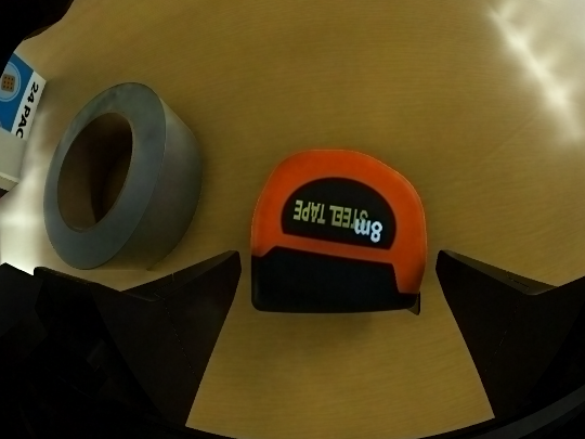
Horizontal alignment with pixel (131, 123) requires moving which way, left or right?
left
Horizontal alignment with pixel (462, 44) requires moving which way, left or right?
right
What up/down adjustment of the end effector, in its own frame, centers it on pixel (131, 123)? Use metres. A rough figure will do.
up by 0.07
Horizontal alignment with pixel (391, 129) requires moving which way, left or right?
right
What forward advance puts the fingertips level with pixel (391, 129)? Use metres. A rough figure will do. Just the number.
0.08
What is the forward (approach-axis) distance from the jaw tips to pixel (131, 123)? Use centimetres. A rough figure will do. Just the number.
3
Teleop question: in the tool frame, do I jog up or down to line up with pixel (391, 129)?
up
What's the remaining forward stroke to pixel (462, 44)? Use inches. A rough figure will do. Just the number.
5
